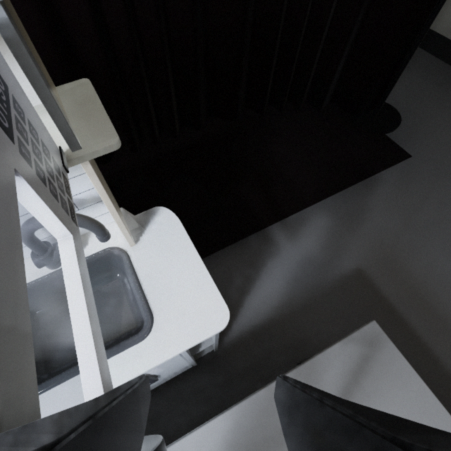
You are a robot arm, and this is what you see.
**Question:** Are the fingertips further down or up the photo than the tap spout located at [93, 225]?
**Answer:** In the photo, the fingertips appear further down.

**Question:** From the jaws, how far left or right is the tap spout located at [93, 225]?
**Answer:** I'd say 16.5 centimeters to the left.

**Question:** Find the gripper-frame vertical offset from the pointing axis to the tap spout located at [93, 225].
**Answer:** Move the gripper 6.5 centimeters down.

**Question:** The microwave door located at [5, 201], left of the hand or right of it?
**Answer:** Left, judging by the image.

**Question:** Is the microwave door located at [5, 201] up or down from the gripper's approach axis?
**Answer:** The gripper should go up.

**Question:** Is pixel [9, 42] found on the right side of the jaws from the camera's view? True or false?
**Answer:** false

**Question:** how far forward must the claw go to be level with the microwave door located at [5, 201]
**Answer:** About 4.2 centimeters along the axis.

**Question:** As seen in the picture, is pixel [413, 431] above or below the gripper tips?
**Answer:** In the picture, pixel [413, 431] is below the gripper tips.

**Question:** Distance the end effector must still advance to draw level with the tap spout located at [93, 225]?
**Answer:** 31.2 centimeters forward.

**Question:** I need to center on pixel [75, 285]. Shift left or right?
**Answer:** I'm going with left.

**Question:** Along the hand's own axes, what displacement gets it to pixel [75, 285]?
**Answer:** Move the gripper 9.1 centimeters to the left, 1.7 centimeters down and 8.8 centimeters forward.

